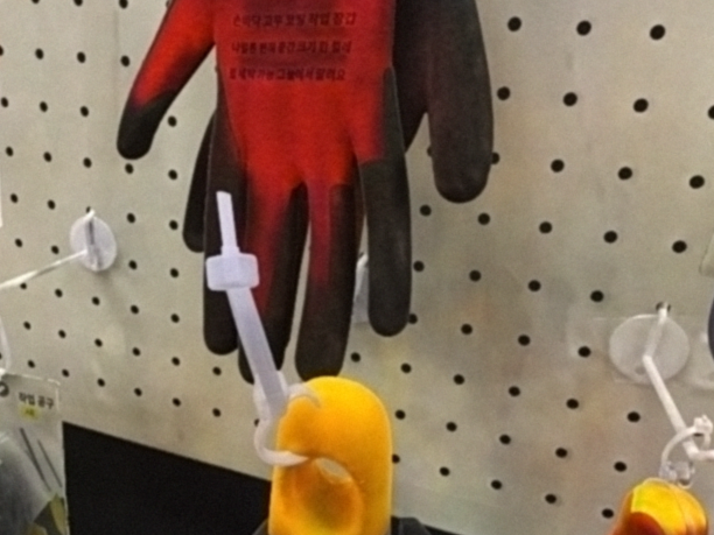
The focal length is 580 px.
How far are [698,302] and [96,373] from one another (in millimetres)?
355

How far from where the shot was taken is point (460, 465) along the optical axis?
317mm

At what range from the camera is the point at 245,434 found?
14.07 inches

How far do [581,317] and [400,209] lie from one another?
0.478 ft

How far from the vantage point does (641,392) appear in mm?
277

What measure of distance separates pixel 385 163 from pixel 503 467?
0.683 ft

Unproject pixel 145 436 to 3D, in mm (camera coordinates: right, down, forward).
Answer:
(-142, 113, 384)

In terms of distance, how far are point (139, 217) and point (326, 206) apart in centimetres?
19.6

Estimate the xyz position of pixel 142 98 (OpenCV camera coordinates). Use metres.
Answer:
(-0.077, -0.061, 0.211)

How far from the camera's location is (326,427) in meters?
0.077

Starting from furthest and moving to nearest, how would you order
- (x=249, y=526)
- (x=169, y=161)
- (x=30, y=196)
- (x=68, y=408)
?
(x=249, y=526) → (x=68, y=408) → (x=30, y=196) → (x=169, y=161)

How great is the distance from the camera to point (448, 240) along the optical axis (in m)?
0.287

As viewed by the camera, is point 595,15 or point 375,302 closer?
point 375,302

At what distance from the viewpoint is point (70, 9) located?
0.320m

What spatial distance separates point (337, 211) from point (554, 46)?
139 mm

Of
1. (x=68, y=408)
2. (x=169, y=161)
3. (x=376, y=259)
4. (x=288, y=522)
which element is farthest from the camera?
(x=68, y=408)

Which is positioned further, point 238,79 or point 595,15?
point 595,15

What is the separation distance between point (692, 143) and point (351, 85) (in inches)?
6.31

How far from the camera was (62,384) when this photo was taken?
395 mm

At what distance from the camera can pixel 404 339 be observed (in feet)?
1.011

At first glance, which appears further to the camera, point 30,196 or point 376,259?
point 30,196

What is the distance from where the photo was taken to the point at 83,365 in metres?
0.385

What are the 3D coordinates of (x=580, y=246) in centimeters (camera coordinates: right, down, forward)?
(10.5, -1.0, 26.9)
